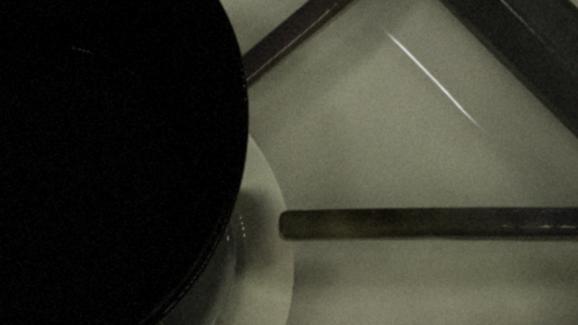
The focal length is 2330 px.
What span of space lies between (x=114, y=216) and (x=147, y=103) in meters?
0.03

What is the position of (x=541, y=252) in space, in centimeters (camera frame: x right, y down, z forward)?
(6.0, 2.1, 55.3)

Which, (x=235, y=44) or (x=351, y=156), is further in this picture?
(x=351, y=156)

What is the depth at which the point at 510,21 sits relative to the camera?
55.0 centimetres

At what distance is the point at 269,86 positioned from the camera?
1.857 feet

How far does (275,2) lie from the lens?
574 mm

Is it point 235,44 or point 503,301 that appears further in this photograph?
point 503,301

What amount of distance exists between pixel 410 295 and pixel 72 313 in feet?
0.30

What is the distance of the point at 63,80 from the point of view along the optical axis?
1.691ft

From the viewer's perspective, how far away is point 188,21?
19.13 inches

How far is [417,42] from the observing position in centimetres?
56.6

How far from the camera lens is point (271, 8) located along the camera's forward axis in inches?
22.56

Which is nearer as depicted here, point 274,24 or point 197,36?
point 197,36

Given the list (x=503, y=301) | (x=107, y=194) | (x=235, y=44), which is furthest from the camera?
(x=503, y=301)

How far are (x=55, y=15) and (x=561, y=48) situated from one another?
120mm

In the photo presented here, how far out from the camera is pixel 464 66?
56.1cm

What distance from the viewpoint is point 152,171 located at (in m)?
0.51

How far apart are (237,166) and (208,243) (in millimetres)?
17

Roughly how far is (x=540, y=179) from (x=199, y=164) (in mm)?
97

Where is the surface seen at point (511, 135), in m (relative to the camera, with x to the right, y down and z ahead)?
(0.053, -0.007, 0.558)

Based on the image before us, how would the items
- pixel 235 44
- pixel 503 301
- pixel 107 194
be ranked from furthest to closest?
pixel 503 301, pixel 107 194, pixel 235 44

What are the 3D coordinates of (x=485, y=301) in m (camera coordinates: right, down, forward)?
(0.046, 0.033, 0.549)

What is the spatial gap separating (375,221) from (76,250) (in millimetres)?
65
